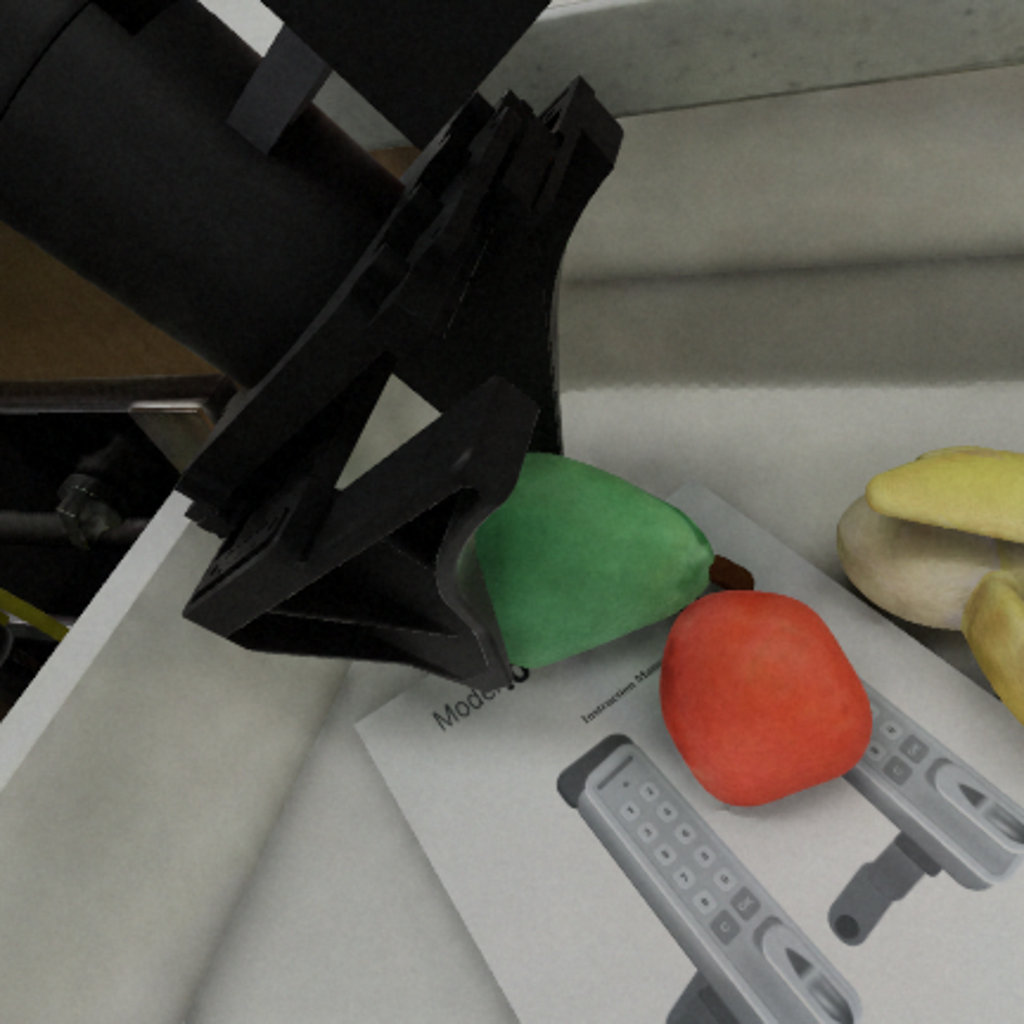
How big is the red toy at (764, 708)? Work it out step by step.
Real span ~ 5.3 cm
Edges: (708, 595), (805, 789)
Span in pixels = sqrt((805 - 708)**2 + (789 - 595)**2) = 217 px
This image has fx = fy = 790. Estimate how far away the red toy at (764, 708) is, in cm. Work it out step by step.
Depth = focal length * real span / span in pixels = 790 * 5.3 / 217 = 19.3 cm
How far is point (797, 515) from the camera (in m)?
0.283
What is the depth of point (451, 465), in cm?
11.9
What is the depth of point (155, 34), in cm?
13.4
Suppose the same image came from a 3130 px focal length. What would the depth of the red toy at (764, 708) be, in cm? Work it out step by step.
Depth = focal length * real span / span in pixels = 3130 * 5.3 / 217 = 76.4 cm
